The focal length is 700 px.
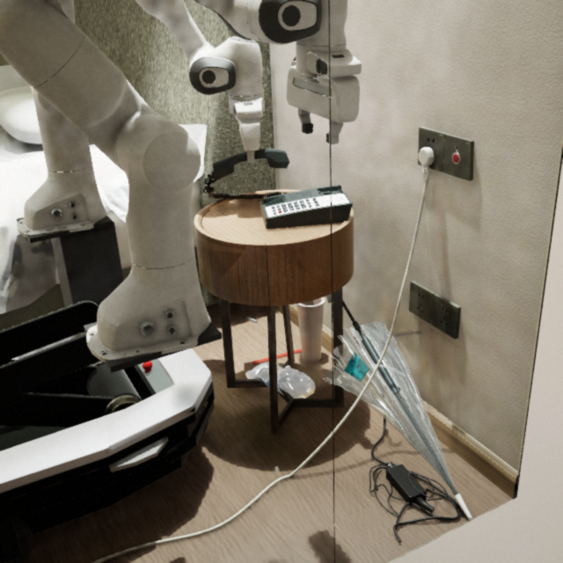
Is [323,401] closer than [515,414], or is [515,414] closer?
[515,414]

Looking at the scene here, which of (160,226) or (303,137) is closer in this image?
(160,226)

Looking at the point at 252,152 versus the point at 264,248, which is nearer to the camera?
the point at 264,248

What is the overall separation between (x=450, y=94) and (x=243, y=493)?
3.300 feet

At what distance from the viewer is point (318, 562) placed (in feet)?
4.732

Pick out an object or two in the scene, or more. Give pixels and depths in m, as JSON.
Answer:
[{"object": "wall socket plate", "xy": [445, 148], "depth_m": 1.500}, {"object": "black phone handset", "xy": [224, 164], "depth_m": 1.788}, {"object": "cup", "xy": [309, 327], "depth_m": 2.081}, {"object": "transparent umbrella", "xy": [404, 412], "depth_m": 1.666}, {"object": "black power adapter", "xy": [410, 496], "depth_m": 1.565}, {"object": "clear plastic bag", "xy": [293, 379], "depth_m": 1.985}]

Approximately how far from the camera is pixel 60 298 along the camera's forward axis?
6.723 feet

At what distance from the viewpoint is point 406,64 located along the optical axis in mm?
1558

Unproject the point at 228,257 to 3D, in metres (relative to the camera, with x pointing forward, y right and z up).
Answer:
(1.610, -0.123, 0.056)

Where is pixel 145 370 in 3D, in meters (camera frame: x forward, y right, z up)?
(1.673, -0.325, -0.214)

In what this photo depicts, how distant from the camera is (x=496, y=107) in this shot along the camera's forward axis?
1.358 meters

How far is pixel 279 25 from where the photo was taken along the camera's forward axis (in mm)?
1121

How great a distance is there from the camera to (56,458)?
53.79 inches

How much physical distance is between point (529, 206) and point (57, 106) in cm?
87.3

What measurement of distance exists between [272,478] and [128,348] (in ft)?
2.112

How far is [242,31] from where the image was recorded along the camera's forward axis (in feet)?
3.959

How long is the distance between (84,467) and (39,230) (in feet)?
2.068

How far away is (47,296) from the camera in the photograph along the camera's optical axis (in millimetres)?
2028
